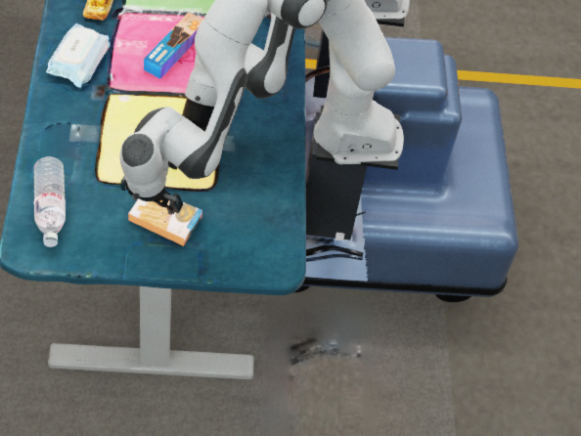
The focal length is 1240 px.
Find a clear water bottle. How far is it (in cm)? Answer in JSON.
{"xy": [52, 196], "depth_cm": 286.7}
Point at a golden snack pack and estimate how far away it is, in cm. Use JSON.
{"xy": [95, 11], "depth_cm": 329.9}
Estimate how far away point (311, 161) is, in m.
3.093
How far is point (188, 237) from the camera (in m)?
2.886
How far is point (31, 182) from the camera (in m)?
2.977
